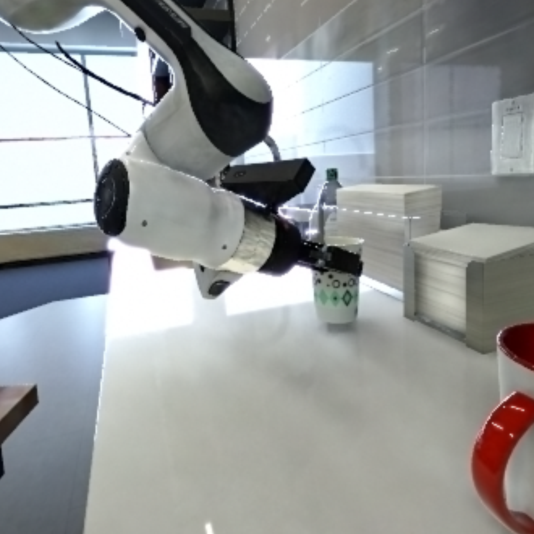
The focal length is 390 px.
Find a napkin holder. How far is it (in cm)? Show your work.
Pixel: (526, 300)
Opposite edges: (492, 260), (492, 352)
Size in pixels = 352 − 260 = 92 px
Physical size ≈ 11.0 cm
Distance from the camera = focal length × physical size / size in pixels = 390 × 11.0 / 92 = 46.6 cm
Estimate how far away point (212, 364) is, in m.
0.477
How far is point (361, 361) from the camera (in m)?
0.462
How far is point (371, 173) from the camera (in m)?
0.933
